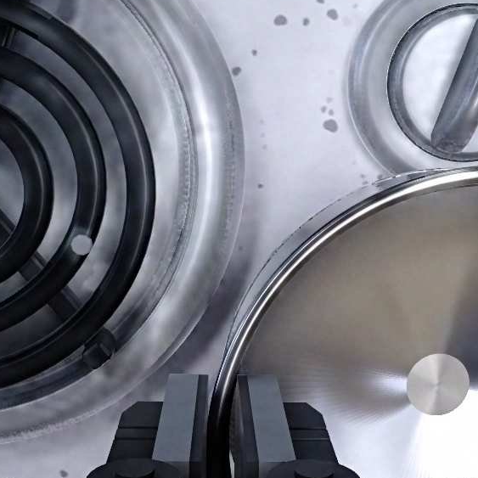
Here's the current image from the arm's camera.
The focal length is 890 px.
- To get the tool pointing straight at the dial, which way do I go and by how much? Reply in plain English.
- 56 mm to the right and 57 mm up in the end effector's frame.
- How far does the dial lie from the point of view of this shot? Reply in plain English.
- 193 mm.
